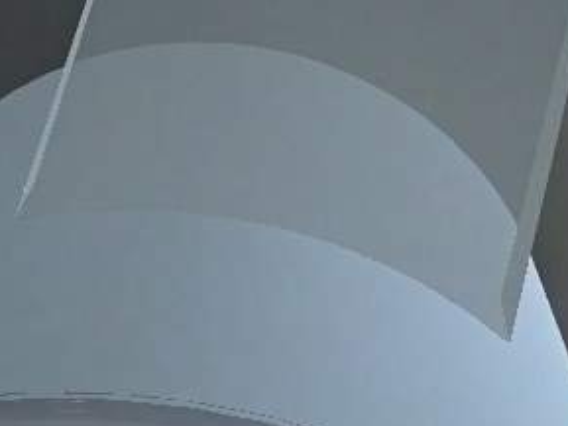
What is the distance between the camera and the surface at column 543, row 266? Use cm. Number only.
10.6
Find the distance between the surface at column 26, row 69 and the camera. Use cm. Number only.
10.2
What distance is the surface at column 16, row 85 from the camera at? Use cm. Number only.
10.3
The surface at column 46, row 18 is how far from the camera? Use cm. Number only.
10.1
